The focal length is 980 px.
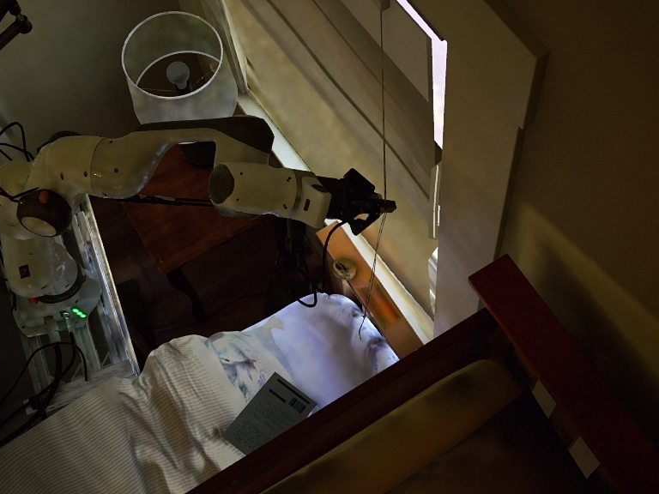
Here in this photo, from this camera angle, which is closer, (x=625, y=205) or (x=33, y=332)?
(x=625, y=205)

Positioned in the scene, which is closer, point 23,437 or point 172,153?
point 23,437

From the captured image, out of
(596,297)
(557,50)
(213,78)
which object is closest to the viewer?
(557,50)

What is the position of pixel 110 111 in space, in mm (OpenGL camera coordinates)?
(-727, 449, -3263)

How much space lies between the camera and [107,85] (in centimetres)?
314.6

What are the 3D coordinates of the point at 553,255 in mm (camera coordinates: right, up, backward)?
(312, -11, -1364)

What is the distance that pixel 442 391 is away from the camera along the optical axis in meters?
1.377

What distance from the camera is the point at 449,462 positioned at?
4.216 ft

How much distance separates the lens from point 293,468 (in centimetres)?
140.4

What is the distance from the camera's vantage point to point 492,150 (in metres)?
1.308

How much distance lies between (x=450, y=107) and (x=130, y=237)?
220.6 centimetres

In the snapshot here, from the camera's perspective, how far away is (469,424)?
135.2cm

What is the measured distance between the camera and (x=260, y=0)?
198.2 cm

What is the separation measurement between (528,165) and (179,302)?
2175 mm

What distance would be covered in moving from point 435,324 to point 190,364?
1.914 feet

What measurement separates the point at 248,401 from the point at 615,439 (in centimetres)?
121.6

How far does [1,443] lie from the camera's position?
2375 millimetres

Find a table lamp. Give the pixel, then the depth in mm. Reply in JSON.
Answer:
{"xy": [155, 34], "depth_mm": 2587}
